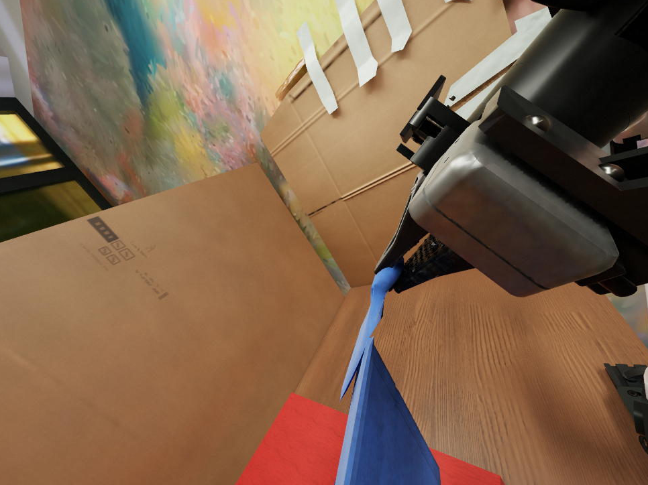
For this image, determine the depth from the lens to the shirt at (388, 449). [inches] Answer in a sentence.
The depth is 7.2 inches.
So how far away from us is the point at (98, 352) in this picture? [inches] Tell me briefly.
Looks like 17.9 inches.
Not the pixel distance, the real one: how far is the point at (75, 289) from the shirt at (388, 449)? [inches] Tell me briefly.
Looks like 24.9 inches.
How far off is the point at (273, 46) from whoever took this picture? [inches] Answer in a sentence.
Its depth is about 29.8 inches.
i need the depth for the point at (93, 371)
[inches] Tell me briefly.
17.4 inches, roughly.
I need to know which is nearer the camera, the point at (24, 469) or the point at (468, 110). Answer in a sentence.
Pretty sure it's the point at (24, 469).
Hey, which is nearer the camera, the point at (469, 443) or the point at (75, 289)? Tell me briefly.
the point at (469, 443)
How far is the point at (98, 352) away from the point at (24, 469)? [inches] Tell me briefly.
Looks like 6.8 inches.
